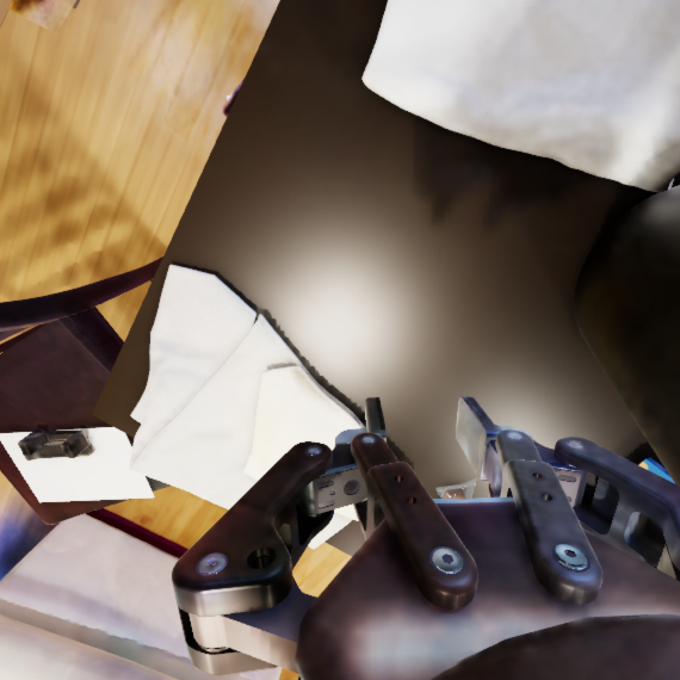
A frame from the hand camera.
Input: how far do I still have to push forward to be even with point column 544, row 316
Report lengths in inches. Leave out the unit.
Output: 7.6
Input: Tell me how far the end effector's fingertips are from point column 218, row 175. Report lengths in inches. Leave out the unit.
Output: 11.3
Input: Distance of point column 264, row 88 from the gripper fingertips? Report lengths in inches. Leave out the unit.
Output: 11.5
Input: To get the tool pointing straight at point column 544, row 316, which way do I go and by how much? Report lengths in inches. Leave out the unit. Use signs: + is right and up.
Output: (6.2, 0.3)
